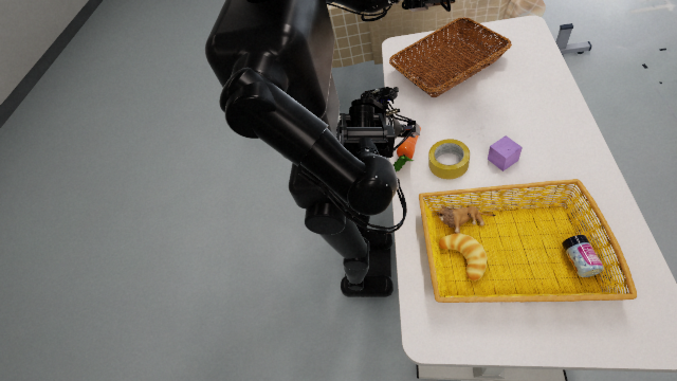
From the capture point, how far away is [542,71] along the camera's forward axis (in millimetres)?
1203

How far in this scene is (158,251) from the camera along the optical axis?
2058 mm

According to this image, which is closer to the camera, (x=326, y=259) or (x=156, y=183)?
(x=326, y=259)

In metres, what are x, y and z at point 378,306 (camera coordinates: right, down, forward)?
(0.175, 0.511, 1.635)

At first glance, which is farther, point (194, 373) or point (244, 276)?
point (244, 276)

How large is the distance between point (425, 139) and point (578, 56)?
172.5 centimetres

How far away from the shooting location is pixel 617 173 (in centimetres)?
95.1

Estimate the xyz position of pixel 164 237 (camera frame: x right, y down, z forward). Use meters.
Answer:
(-0.988, 0.267, 2.104)

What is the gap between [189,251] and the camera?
201.3cm

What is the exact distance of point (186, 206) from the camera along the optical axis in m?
2.200

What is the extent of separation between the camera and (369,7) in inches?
41.45

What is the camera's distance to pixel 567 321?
0.785 meters

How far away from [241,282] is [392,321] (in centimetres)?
76.6

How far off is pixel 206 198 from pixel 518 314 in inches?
72.41

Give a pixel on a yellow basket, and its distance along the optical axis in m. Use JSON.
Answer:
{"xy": [514, 259], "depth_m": 0.878}

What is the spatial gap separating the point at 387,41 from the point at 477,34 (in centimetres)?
33.6

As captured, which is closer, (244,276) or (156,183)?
(244,276)

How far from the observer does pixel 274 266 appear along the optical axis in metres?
1.855

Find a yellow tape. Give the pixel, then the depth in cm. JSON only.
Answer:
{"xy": [460, 147], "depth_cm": 104.2}

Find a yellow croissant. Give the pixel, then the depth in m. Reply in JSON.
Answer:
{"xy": [477, 256], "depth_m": 0.859}

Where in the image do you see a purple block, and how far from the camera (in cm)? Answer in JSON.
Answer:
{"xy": [506, 147], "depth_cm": 99.5}

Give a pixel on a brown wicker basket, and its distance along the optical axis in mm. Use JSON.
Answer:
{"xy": [446, 72], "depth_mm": 1291}
